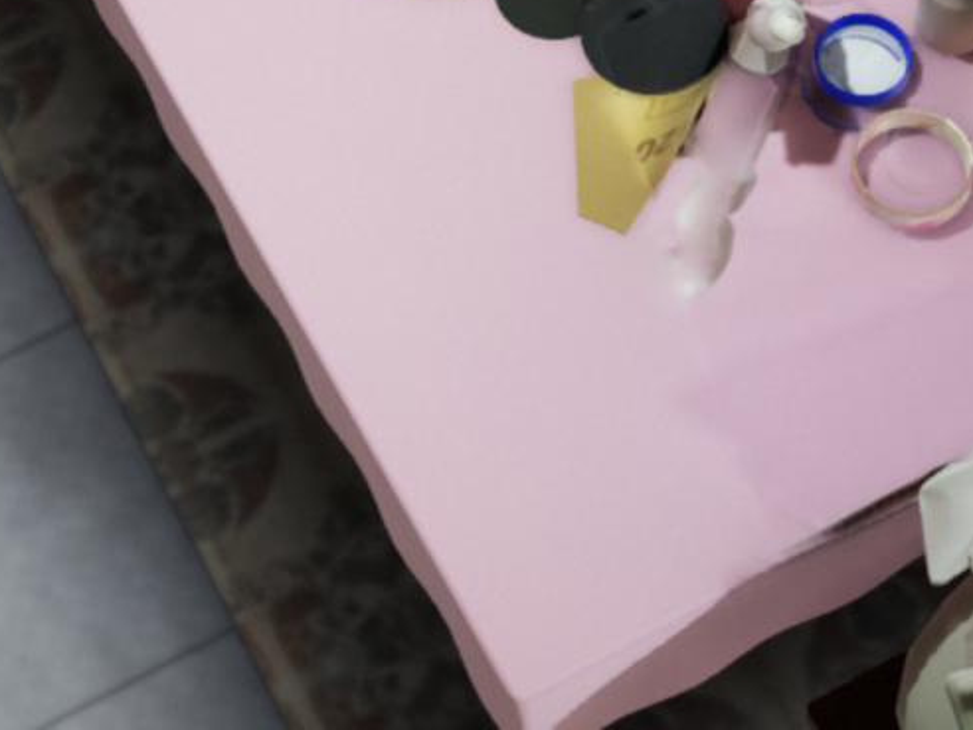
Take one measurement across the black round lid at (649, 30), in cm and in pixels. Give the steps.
Physical size ≈ 11.4 cm
Edges: (579, 30), (729, 30)
Size in the image = 729 - 579 = 150 px
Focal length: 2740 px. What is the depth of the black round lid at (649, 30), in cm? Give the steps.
Distance from the camera = focal length × physical size / size in the image = 2740 × 11.4 / 150 = 208.2 cm
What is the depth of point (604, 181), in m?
2.05
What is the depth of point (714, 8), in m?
2.11
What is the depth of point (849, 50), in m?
2.08
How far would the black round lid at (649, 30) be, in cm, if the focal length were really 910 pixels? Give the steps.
Distance from the camera = focal length × physical size / size in the image = 910 × 11.4 / 150 = 69.2 cm
